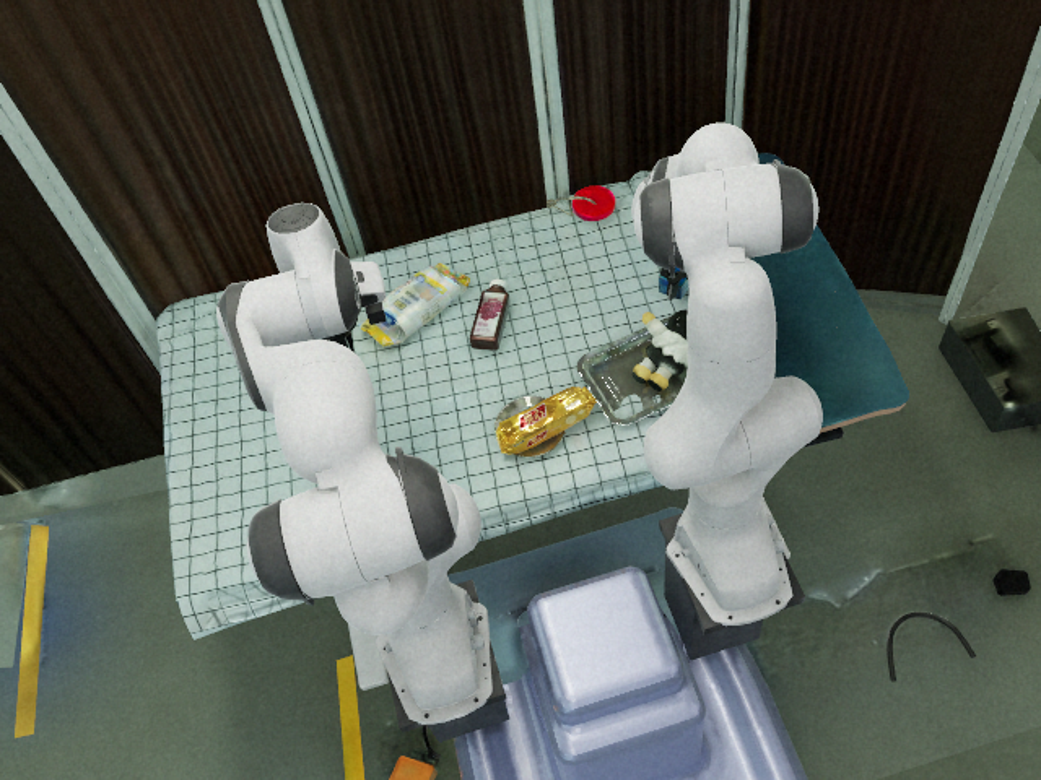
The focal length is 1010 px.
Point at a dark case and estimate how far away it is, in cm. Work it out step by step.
Location: (1004, 392)
Endpoints: (985, 313), (1004, 430)
Span in the image = √((1004 - 985)² + (430 - 313)²) = 119 px
True span ≈ 31.1 cm
Depth = focal length × true span / span in the image = 1010 × 31.1 / 119 = 264.0 cm
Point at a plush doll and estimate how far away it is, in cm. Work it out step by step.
Location: (672, 346)
Endpoints: (660, 321), (660, 391)
Span in the image = 391 - 321 = 70 px
True span ≈ 13.5 cm
Depth = focal length × true span / span in the image = 1010 × 13.5 / 70 = 194.8 cm
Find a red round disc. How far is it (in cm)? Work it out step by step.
Location: (597, 197)
Endpoints: (546, 203), (614, 203)
Span in the image = 614 - 546 = 68 px
True span ≈ 14.7 cm
Depth = focal length × true span / span in the image = 1010 × 14.7 / 68 = 218.3 cm
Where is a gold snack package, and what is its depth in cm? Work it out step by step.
Location: (537, 426)
Endpoints: (497, 443), (593, 396)
Span in the image = √((593 - 497)² + (443 - 396)²) = 107 px
True span ≈ 19.3 cm
Depth = focal length × true span / span in the image = 1010 × 19.3 / 107 = 182.2 cm
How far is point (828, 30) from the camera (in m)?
2.093
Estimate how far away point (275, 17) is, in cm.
182.3
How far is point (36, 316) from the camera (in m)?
2.035
